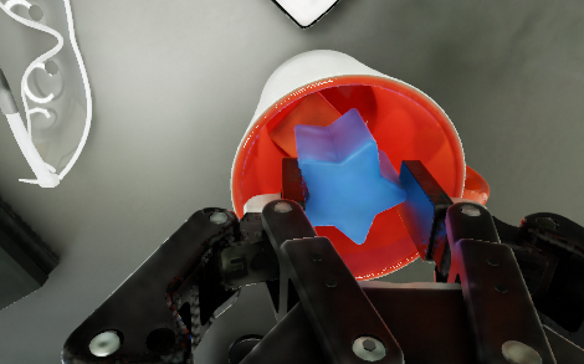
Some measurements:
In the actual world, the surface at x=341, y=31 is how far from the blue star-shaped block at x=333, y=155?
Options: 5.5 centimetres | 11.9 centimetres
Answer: 11.9 centimetres
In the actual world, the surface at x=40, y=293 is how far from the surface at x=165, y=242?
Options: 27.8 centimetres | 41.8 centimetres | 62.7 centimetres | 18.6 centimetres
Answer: 27.8 centimetres
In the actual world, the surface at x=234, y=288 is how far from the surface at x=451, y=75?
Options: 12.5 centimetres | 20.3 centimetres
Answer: 20.3 centimetres
